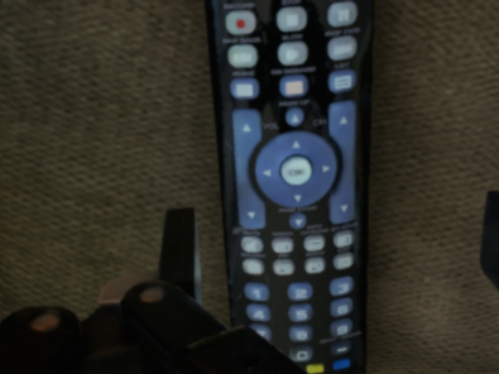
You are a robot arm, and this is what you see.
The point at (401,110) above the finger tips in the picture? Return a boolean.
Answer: True.
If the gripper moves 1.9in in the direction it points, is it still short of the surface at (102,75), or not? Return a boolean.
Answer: True
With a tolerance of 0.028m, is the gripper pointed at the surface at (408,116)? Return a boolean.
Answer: False
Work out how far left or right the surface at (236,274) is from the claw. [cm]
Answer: With respect to the gripper tips, the lateral displacement of the surface at (236,274) is 2.1cm to the left.
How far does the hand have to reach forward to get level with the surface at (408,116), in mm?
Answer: Along where the gripper points, the separation between its tips and the surface at (408,116) is 74mm.
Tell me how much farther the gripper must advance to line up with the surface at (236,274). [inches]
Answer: Looking down the gripper's axis, the fingertips are behind the surface at (236,274) by 1.7in.
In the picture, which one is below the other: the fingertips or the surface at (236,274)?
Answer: In the picture, the surface at (236,274) is below the fingertips.
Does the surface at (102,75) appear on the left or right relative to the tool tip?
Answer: Relative to the end effector, the surface at (102,75) falls on the left.
